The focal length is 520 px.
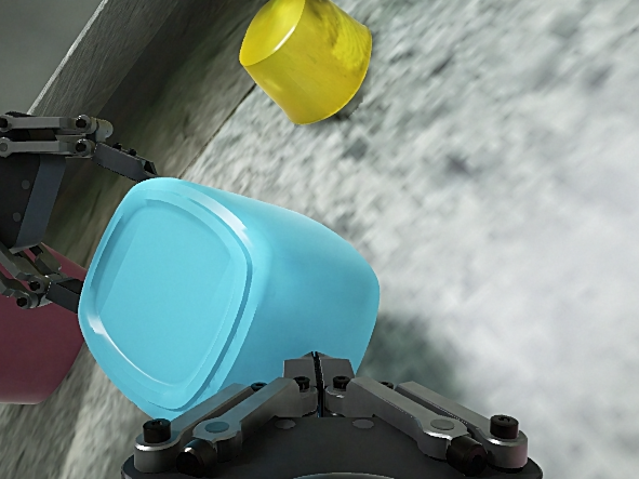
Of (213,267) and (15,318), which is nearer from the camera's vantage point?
(213,267)

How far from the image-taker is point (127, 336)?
23.5 cm

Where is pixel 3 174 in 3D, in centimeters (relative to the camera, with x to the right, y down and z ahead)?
(-18.4, -3.8, 30.0)

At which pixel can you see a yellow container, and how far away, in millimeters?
(314,74), 421 millimeters

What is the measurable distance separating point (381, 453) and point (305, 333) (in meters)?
0.098

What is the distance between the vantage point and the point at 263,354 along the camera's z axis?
0.203m

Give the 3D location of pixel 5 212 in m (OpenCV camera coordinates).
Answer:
(-0.184, -0.016, 0.302)

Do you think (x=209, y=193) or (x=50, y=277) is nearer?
(x=209, y=193)

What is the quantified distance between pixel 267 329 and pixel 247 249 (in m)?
0.032

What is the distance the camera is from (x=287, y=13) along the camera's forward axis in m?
0.415

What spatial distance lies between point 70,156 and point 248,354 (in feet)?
0.652

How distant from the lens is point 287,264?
0.678 ft

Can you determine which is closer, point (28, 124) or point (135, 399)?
point (135, 399)

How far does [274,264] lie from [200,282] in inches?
1.44

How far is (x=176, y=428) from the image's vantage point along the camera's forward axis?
0.118 meters

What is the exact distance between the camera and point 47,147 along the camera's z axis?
28.8 cm

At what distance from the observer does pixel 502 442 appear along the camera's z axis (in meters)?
0.114

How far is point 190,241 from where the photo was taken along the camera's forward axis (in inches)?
8.91
